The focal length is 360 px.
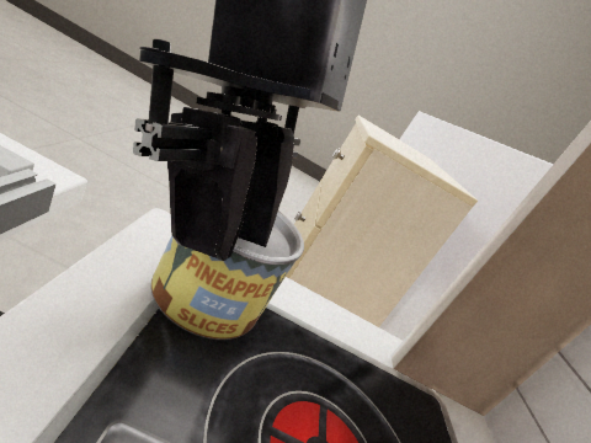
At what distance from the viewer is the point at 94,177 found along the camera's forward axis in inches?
47.18

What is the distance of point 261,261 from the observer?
15.7 centimetres

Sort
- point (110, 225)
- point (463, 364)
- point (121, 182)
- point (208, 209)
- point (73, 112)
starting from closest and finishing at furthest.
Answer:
point (208, 209), point (463, 364), point (110, 225), point (121, 182), point (73, 112)

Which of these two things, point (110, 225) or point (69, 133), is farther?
point (69, 133)

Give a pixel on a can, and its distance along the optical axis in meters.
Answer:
(238, 289), 0.164 meters

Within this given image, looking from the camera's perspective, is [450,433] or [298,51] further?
[450,433]

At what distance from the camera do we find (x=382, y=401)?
0.203 meters

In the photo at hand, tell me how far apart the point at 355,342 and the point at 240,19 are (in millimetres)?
210

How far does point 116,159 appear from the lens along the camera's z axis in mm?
1377

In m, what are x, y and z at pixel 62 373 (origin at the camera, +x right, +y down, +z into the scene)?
(-0.090, 0.058, 0.136)

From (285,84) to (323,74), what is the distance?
0.041ft

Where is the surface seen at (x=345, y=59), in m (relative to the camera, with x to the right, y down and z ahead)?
(0.017, -0.057, 0.126)

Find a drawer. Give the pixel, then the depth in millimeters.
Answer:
(331, 201), 622 millimeters

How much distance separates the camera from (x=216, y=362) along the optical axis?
0.550ft

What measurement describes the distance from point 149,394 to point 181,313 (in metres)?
0.039

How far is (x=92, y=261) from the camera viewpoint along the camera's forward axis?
0.624 ft

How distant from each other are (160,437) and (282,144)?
0.120 m

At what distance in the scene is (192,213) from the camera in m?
0.141

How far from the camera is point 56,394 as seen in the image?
129 millimetres
